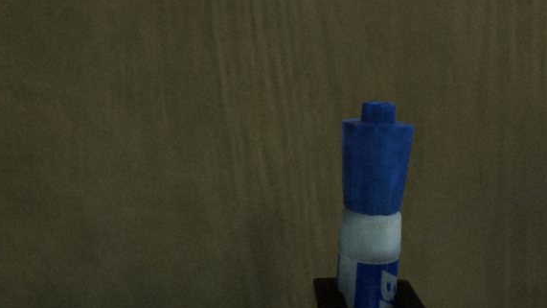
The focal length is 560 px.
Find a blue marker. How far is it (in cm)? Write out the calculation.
Location: (358, 273)
Endpoints: (337, 258), (398, 264)
Apparent size = sqrt((398 - 337)**2 + (264 - 258)**2) = 61 px
True size ~ 1.6 cm
Depth = focal length * true size / apparent size = 560 * 1.6 / 61 = 14.7 cm
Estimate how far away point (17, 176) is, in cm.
24.7
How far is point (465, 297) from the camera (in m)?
0.258
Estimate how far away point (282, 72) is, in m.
0.240
